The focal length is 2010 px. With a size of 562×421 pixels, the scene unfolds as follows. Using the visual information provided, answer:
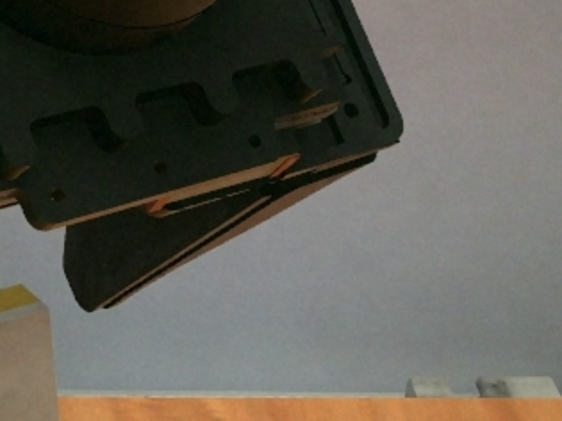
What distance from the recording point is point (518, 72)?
0.557 metres

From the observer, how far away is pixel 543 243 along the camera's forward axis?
1.920ft

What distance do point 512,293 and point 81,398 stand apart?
154 mm

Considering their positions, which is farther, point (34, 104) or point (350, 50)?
point (350, 50)

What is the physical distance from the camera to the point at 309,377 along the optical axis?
1.954 ft

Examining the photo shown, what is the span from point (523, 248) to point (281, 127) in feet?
0.827

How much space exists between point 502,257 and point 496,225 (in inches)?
0.44

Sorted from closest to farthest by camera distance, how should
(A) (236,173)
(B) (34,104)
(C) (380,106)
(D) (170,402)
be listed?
(B) (34,104), (A) (236,173), (C) (380,106), (D) (170,402)

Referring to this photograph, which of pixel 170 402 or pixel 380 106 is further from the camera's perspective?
pixel 170 402

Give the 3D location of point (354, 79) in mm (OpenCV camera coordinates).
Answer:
(13, -24, 366)

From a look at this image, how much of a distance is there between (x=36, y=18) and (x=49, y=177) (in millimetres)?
24

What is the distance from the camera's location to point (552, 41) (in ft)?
1.816

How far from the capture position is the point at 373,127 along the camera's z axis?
364 millimetres

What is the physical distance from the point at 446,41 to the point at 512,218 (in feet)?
0.201

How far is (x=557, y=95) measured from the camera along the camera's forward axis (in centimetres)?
56.2

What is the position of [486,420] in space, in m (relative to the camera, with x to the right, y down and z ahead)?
(0.052, 0.053, 0.505)

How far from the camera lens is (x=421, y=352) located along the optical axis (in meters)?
0.597

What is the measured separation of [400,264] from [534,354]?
55 mm

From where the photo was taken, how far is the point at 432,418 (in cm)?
50.4

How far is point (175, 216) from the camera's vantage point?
0.387 m

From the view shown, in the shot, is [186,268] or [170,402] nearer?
[170,402]

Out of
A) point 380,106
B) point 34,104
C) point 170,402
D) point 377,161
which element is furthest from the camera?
point 377,161

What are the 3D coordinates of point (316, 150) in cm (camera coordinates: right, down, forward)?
(0.6, -1.1, 35.8)
